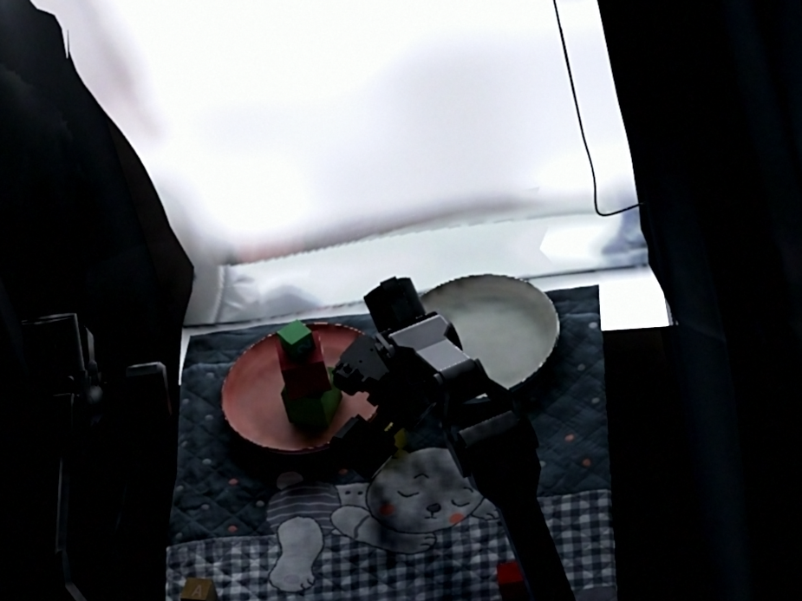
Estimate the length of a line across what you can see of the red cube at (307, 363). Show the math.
True span ≈ 5.2 cm
Edge pixels: (280, 370), (325, 359)
Apparent span = √((325 − 280)² + (370 − 359)²) = 46 px
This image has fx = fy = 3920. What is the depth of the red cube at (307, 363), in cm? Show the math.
Distance = focal length × true span ÷ apparent span = 3920 × 5.2 ÷ 46 = 443.1 cm
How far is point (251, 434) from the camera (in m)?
4.479
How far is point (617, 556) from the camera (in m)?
4.830
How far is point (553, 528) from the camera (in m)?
4.311
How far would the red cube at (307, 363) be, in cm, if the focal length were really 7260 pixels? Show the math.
Distance = focal length × true span ÷ apparent span = 7260 × 5.2 ÷ 46 = 820.7 cm
